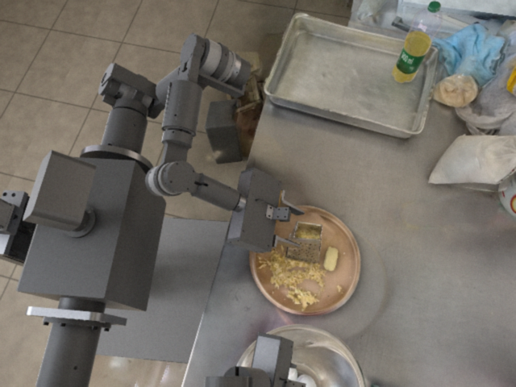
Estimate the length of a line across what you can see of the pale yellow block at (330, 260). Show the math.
Actual size ≈ 5.6 cm
Edge pixels: (328, 270), (333, 248)
Apparent size = √((333 - 328)² + (270 - 248)²) = 23 px
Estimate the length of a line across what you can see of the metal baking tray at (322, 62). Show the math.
Actual size ≈ 46.7 cm
Edge pixels: (277, 56), (431, 95)
Apparent size = √((431 - 277)² + (95 - 56)²) = 159 px
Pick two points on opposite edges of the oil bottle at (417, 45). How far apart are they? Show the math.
Actual size ≈ 7.1 cm
Edge pixels: (404, 39), (428, 51)
Apparent size = √((428 - 404)² + (51 - 39)²) = 27 px
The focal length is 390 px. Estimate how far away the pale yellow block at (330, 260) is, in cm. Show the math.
Distance = focal length × actual size / apparent size = 390 × 5.6 / 23 = 95.0 cm
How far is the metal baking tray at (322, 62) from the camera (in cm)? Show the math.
Distance = focal length × actual size / apparent size = 390 × 46.7 / 159 = 114.5 cm
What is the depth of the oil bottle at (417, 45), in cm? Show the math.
Distance = focal length × actual size / apparent size = 390 × 7.1 / 27 = 102.6 cm
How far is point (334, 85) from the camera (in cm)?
120.4
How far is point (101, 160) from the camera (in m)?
0.82
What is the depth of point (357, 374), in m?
0.81
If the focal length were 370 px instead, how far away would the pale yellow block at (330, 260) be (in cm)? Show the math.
Distance = focal length × actual size / apparent size = 370 × 5.6 / 23 = 90.1 cm
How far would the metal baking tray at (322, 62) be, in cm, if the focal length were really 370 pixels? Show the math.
Distance = focal length × actual size / apparent size = 370 × 46.7 / 159 = 108.7 cm
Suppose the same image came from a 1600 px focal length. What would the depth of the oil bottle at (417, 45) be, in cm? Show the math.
Distance = focal length × actual size / apparent size = 1600 × 7.1 / 27 = 420.7 cm
